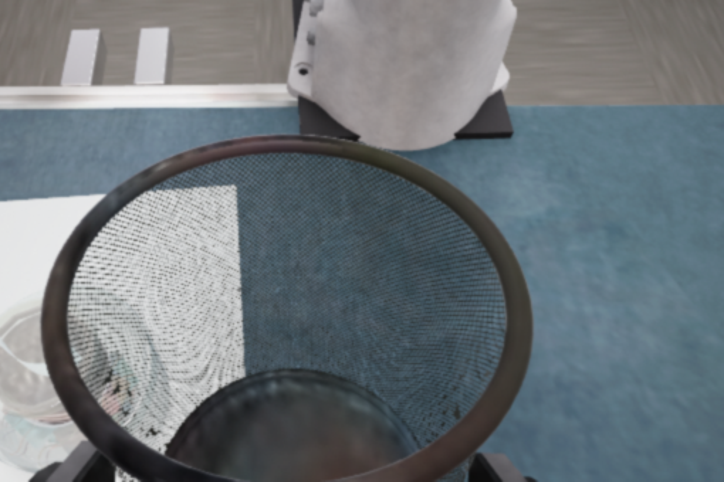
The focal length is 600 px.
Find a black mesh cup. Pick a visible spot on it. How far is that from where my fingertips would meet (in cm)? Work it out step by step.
Where the fingertips would meet: at (289, 479), depth ≈ 14.2 cm
Black mesh cup: at (280, 410), depth ≈ 19.6 cm
Ahead = object depth - fingertip depth = 19.6 - 14.2 = 5.4 cm
Right of the fingertips ≈ -0.2 cm
Down from the fingertips ≈ 0.0 cm
Total distance = sqrt(ahead^2 + right^2 + down^2) = sqrt(5.4^2 + (-0.2)^2 + 0.0^2) = 5.4 cm
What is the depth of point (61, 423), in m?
0.308
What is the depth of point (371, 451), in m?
0.185
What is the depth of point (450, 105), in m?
0.451
